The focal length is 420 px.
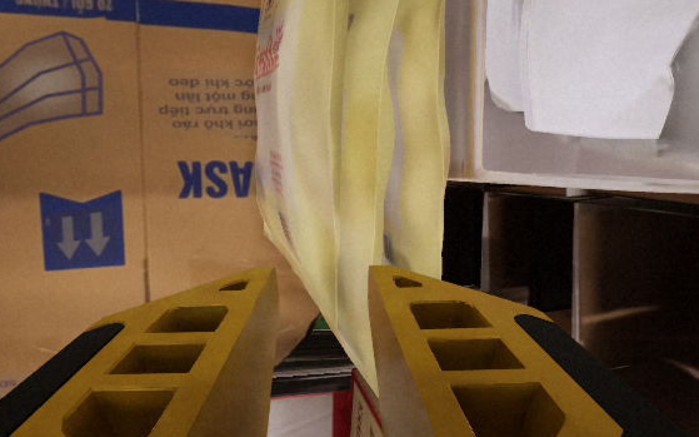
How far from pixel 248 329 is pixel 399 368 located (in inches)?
1.01

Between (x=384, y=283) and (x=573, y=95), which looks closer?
(x=384, y=283)

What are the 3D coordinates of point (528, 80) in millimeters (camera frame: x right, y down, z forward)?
(89, -69, 211)

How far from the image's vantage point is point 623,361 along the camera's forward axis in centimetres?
53.2

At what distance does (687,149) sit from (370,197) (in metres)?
0.249

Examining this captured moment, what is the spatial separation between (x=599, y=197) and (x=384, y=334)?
1.679 feet

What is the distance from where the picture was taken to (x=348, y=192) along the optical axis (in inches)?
6.77

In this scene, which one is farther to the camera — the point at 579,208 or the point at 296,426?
the point at 579,208

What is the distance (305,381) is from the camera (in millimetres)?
393

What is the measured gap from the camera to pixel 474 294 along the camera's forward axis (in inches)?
3.06

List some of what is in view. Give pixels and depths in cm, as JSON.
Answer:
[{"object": "yellow bag", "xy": [306, 229], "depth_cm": 17.7}]

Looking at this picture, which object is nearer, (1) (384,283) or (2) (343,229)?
(1) (384,283)

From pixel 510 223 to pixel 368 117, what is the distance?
0.557m

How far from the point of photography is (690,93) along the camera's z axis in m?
0.280

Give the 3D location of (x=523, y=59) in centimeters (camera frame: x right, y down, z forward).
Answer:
(8.8, -8.1, 21.3)

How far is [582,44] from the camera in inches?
8.50

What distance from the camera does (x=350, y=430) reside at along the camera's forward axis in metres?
0.382

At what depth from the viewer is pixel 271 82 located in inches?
7.86
